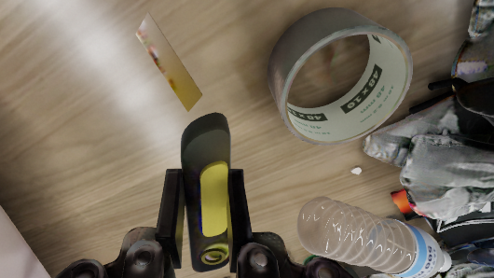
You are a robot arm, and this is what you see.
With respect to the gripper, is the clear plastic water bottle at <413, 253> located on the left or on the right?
Should be right.
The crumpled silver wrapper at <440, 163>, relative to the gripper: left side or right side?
I'd say right.
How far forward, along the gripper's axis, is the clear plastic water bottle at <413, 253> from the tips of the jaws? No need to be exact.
7 cm forward.
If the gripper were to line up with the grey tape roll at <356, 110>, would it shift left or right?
From what I can see, right.
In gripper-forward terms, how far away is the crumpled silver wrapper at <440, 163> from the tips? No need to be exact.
Roughly 8 cm.
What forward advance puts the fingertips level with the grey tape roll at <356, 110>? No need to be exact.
It's 9 cm.
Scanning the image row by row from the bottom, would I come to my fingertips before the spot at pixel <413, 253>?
No.
